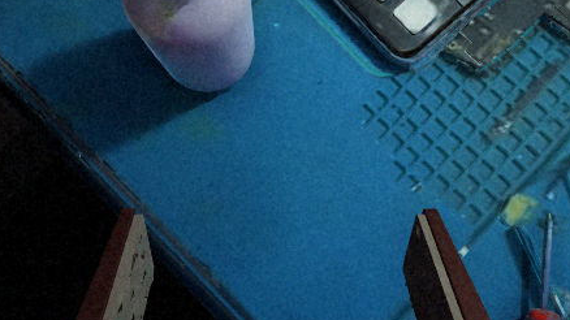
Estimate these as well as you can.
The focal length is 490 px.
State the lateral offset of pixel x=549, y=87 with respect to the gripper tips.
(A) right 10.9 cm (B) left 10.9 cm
A
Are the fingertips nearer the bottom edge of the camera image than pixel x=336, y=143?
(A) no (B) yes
B
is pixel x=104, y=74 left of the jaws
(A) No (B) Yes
B
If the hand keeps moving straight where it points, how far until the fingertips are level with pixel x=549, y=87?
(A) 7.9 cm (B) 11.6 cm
A
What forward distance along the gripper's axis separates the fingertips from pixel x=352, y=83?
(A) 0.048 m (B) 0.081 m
B
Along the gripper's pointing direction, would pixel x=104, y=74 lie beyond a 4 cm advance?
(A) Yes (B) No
A
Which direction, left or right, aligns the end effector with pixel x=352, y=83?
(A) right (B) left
A
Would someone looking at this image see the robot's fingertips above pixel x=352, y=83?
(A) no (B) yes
A
